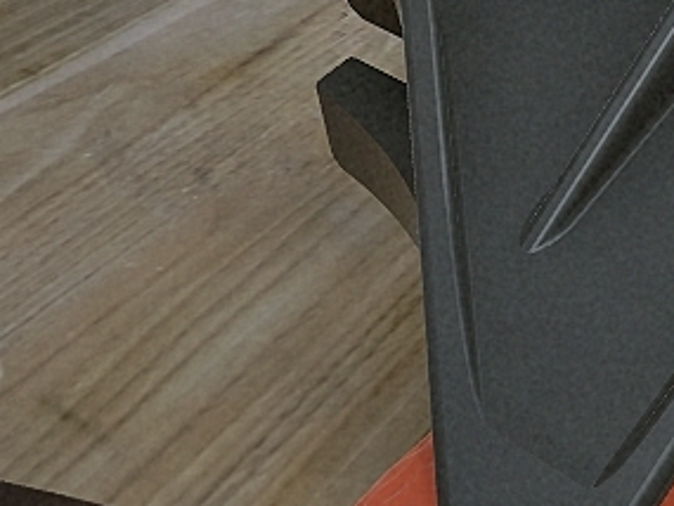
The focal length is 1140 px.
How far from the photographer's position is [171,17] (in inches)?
17.32

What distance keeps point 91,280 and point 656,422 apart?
25.9 cm

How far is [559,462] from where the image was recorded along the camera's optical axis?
0.096 meters

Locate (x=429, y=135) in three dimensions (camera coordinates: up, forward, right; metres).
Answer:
(0.012, 0.116, 0.009)

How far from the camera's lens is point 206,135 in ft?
1.269

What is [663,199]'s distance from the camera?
110 millimetres

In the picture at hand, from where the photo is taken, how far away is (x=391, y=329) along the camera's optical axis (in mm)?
323

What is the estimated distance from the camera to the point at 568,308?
0.105m

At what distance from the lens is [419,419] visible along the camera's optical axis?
299 mm

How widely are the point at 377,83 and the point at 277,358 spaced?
0.429 feet

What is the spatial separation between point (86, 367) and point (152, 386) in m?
0.018

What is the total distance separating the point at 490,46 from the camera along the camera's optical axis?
127mm

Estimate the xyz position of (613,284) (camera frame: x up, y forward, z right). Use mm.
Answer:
(-3, 106, 26)

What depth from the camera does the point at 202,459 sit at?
29.1 centimetres

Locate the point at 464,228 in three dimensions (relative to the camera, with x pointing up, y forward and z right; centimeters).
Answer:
(0.2, 11.3, 1.3)

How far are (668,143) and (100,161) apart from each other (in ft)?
0.927
